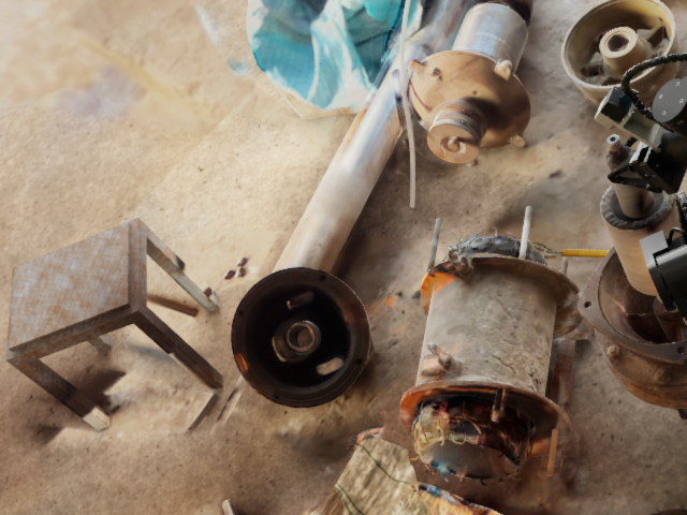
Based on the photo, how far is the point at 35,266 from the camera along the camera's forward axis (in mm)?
2689

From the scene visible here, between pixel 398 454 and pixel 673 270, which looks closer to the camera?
pixel 673 270

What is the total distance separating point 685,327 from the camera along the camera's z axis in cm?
201.8

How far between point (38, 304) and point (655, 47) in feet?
4.239

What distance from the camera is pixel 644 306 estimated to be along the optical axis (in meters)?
2.117

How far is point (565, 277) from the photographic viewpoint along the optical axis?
2.216 m

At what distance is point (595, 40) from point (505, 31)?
0.179 meters

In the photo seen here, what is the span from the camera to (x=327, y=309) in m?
2.575

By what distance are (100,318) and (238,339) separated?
26.1cm

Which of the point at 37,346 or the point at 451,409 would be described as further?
the point at 37,346

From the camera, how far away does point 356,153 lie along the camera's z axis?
9.075 feet

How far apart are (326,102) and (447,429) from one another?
106.5cm

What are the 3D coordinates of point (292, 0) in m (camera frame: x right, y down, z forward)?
(-0.113, -0.567, 3.002)

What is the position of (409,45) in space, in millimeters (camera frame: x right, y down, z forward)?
(139, -447, 2865)

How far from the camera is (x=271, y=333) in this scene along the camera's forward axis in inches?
102.07

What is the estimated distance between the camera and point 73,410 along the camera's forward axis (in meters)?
2.751

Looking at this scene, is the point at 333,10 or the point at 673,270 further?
the point at 333,10
